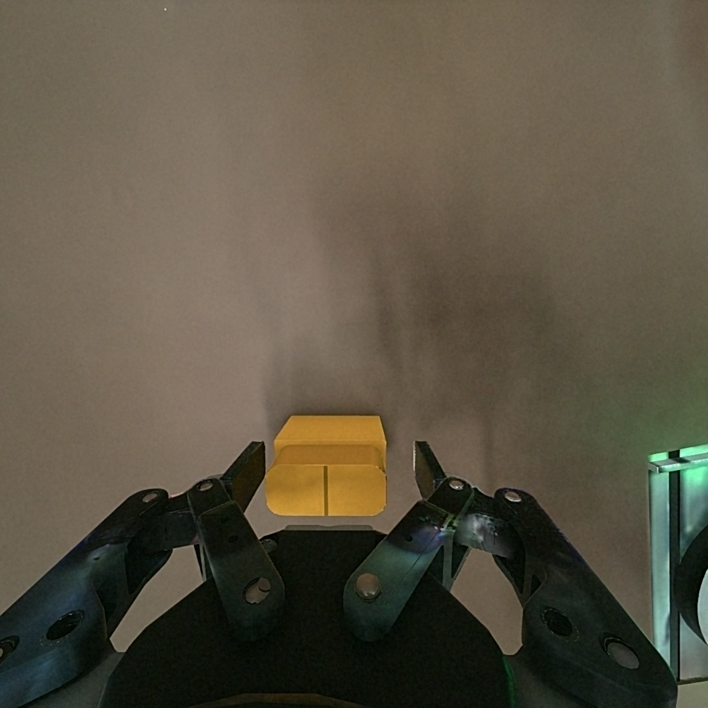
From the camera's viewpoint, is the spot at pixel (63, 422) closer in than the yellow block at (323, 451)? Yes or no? no
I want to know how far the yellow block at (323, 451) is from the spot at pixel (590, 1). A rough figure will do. approximately 29 cm
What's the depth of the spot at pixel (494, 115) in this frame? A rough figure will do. approximately 15 cm
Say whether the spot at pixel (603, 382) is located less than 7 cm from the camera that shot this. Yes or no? no
